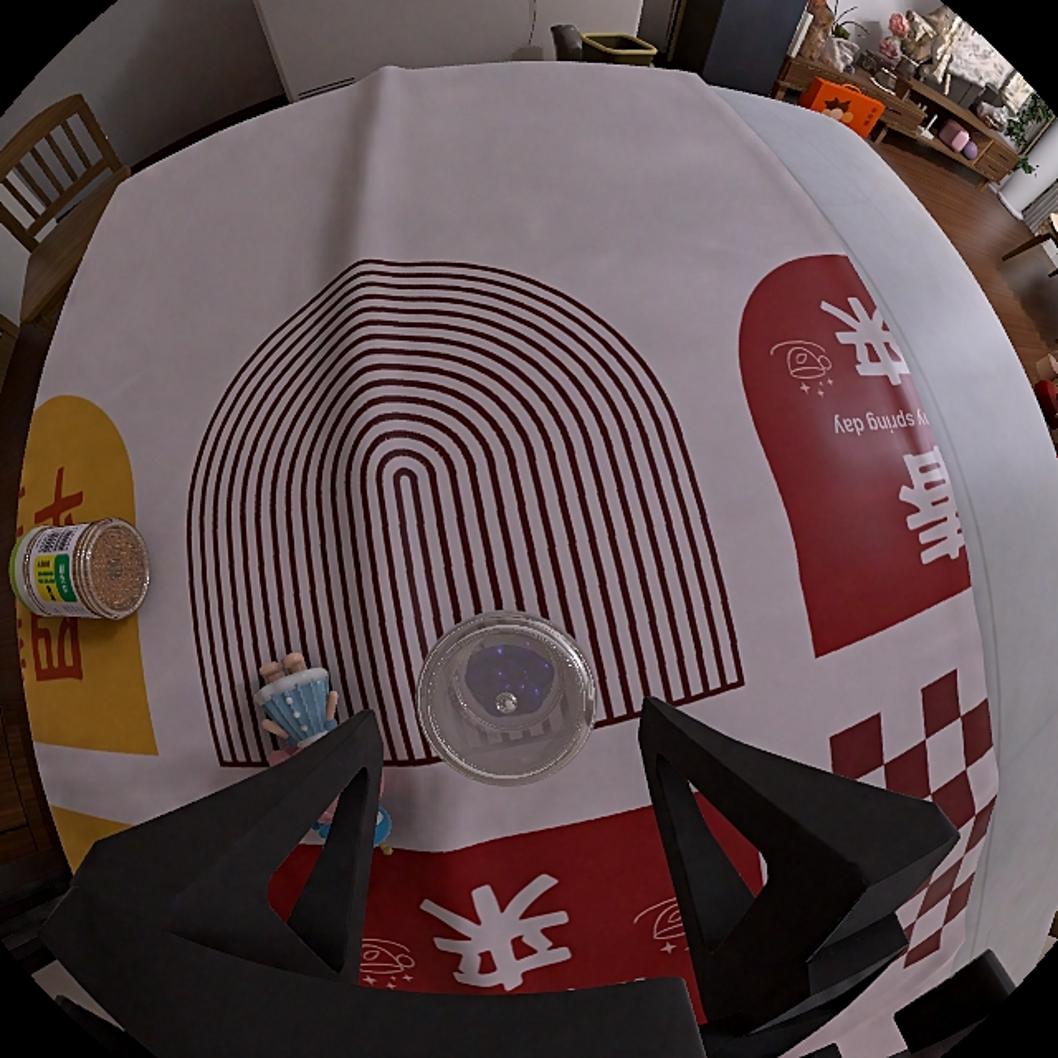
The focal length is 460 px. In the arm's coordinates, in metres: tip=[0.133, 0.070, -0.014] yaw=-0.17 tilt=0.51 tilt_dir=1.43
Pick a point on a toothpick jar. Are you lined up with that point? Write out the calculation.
Toothpick jar: at (65, 572)
Going straight down, the gripper lands at: (511, 701)
Offset right in the picture ≈ -0.176 m
Offset up in the picture ≈ 0.042 m
Picture right, in the arm's axes = (cos(yaw), sin(yaw)) = (cos(-0.17), sin(-0.17)) = (0.986, -0.169)
Picture up, in the arm's axes = (-sin(yaw), cos(yaw)) = (0.169, 0.986)
Move = offset right · picture right + offset up · picture up = -0.176 · (0.986, -0.169) + 0.042 · (0.169, 0.986) = (-0.166, 0.071) m
New position = tip + move = (0.133, 0.070) + (-0.166, 0.071) = (-0.033, 0.141) m
Distance to move = √((-0.166)² + 0.071²) = 0.181 m
Lined up (within 0.02 m)? 0.181 ≥ 0.02, so no
